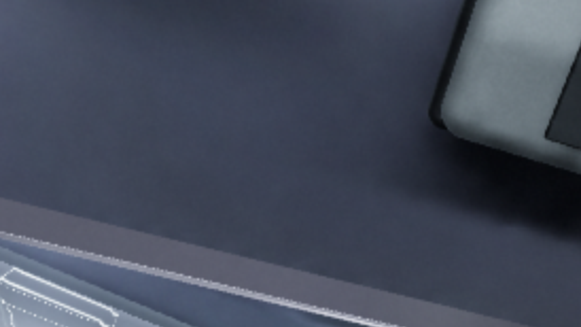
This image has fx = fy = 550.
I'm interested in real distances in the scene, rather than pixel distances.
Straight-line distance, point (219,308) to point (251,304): 1.2 cm.
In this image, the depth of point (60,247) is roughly 20.8 cm.
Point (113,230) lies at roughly 22.9 cm from the camera.
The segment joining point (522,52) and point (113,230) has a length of 60.5 cm.
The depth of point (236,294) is 20.3 cm.
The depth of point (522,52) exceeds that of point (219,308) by 47.0 cm.
